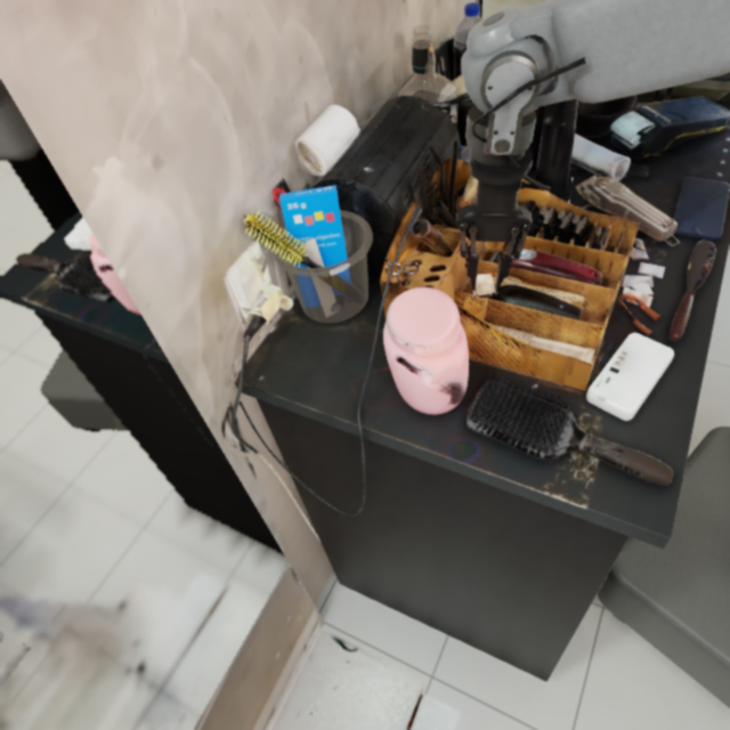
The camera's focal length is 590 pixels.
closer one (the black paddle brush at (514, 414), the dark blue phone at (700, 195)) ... black paddle brush
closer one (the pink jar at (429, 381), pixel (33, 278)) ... pixel (33, 278)
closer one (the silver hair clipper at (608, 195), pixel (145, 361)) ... pixel (145, 361)
